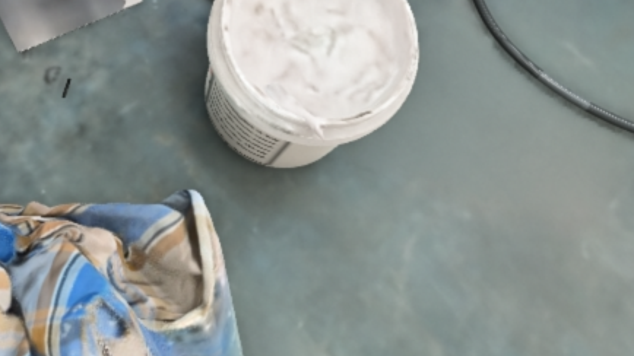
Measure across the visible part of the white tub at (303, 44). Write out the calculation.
True size ≈ 12.4 cm
Opposite edges: (207, 54), (417, 54)
Size in the image = 417 - 207 = 210 px
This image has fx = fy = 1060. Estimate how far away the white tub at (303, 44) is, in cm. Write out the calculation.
Distance from the camera = focal length * true size / size in the image = 1060 * 12.4 / 210 = 62.6 cm
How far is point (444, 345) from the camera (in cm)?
66.4
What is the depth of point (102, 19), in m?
0.72
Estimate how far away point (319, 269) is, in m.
0.67
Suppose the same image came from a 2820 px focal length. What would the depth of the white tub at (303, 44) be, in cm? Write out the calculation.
Distance from the camera = focal length * true size / size in the image = 2820 * 12.4 / 210 = 166.5 cm
